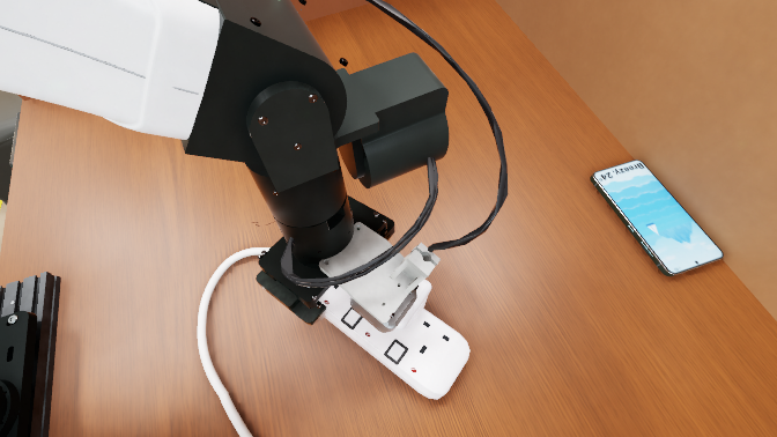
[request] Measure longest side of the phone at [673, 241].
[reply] 5.8 in
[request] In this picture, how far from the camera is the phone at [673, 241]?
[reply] 15.1 in
